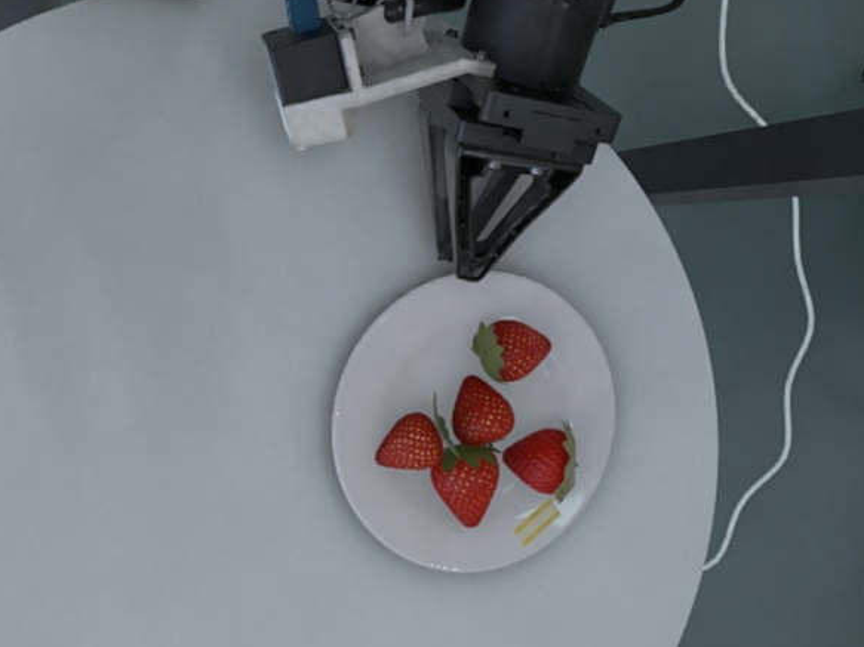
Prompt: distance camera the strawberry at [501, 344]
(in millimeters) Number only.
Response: 451

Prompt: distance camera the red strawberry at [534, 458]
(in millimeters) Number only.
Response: 463

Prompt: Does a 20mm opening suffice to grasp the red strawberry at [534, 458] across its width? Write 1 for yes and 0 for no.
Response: 0

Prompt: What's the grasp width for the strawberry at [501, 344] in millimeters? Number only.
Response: 36

